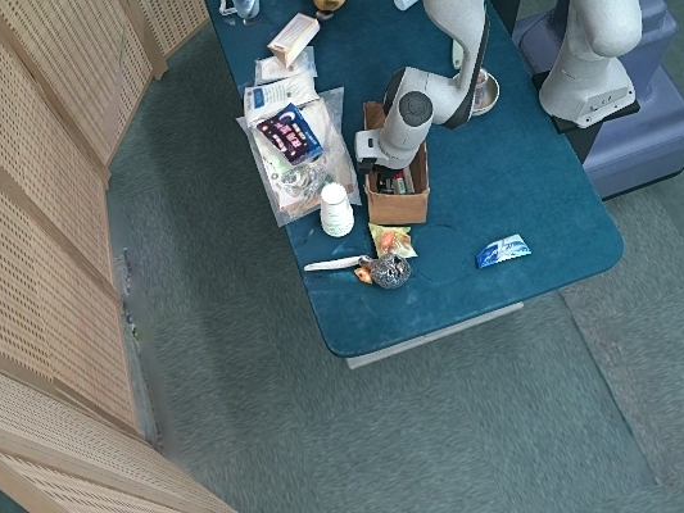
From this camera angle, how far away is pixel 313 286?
1.661 m

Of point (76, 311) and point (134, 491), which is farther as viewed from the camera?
point (76, 311)

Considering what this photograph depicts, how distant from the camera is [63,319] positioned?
185.1 cm

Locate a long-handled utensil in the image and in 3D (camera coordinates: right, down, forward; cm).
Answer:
[395, 276], at (11.8, 4.3, 160.9)

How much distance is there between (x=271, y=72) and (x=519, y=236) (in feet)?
2.495

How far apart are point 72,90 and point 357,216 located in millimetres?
1159

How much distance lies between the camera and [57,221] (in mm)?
2019

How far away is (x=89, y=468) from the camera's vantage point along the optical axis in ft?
2.881

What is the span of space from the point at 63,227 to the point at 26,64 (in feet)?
1.562

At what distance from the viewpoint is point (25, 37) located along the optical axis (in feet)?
6.655

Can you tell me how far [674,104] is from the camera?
221.2cm

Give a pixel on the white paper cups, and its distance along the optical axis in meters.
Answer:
(331, 194), 1.594 meters

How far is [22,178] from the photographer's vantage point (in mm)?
1833

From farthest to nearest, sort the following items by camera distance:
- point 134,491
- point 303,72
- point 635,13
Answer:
point 303,72 > point 635,13 > point 134,491

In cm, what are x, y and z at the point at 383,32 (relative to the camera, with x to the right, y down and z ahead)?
(10.8, -59.1, 193.7)

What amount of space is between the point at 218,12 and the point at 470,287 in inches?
40.61

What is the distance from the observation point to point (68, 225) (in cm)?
211.2

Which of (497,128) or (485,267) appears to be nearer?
(485,267)

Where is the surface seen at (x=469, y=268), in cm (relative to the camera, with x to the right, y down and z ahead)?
(28.6, 2.7, 165.8)
